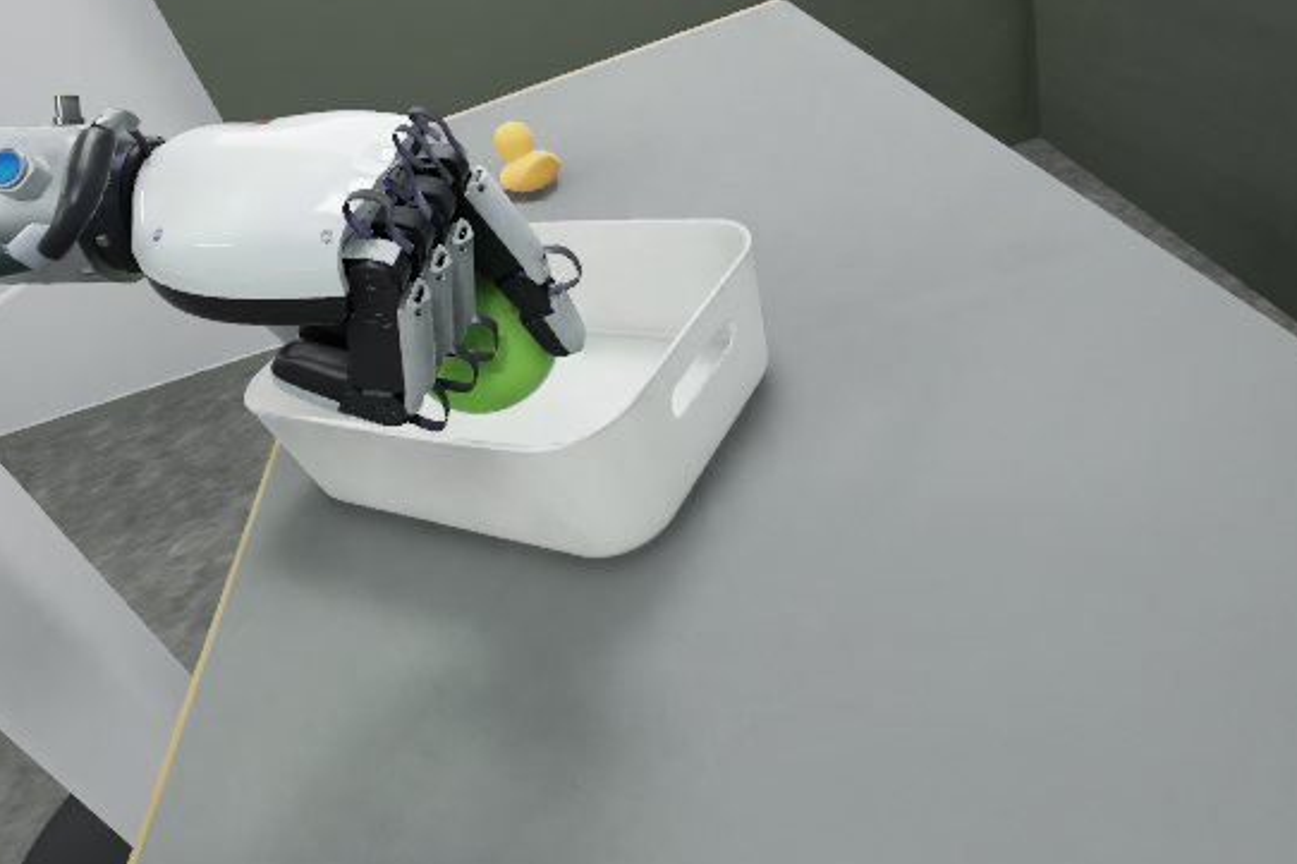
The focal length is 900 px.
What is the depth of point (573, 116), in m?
1.122
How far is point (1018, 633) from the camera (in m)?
0.374
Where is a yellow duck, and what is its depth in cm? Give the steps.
Pixel: (522, 163)
Edges: (495, 135), (543, 186)
Apparent span = √((543 - 495)² + (186 - 135)²) = 70 px
Actual span ≈ 7.3 cm
Distance from the camera = focal length · actual span / apparent span = 900 · 7.3 / 70 = 93.9 cm
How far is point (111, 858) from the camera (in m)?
1.088
